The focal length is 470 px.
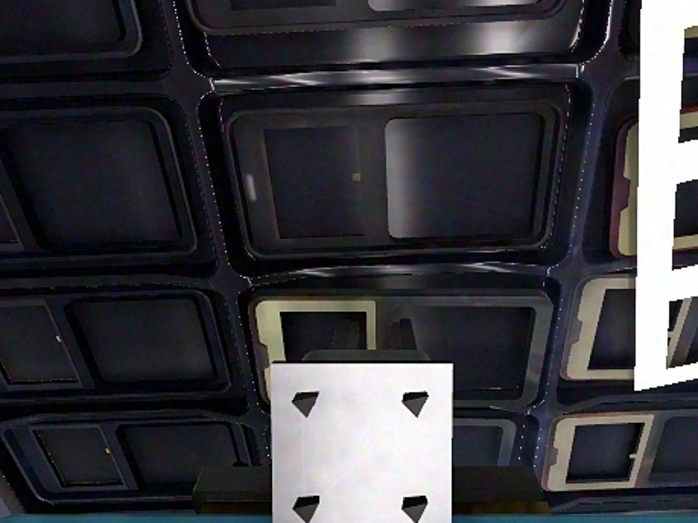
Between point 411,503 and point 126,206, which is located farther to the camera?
point 126,206

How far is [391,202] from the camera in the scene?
16.0cm

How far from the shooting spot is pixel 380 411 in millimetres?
69

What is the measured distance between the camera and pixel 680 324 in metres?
0.17

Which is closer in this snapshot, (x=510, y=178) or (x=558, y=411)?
(x=510, y=178)

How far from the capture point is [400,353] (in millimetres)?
82

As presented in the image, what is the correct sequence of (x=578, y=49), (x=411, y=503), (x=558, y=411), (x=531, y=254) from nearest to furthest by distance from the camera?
(x=411, y=503) → (x=578, y=49) → (x=531, y=254) → (x=558, y=411)

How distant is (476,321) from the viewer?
0.586 feet

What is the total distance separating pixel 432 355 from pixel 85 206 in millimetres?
137

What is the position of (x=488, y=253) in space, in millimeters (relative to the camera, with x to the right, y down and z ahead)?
(51, -3, 165)

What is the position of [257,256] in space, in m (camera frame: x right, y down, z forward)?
(-0.031, -0.002, 0.165)

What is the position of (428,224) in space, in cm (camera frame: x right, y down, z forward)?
(2.8, -1.3, 16.3)

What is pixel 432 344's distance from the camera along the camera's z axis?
184 mm

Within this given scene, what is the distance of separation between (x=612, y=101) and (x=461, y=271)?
0.235ft

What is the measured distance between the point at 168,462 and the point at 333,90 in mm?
183

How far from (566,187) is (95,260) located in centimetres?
16.8

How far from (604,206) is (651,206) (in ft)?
0.05

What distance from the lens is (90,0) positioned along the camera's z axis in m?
0.14

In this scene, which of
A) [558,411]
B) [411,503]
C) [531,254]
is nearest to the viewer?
[411,503]

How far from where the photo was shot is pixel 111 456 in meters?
0.22

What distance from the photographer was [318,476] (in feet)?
0.23

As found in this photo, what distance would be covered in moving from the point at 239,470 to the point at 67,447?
0.17 m
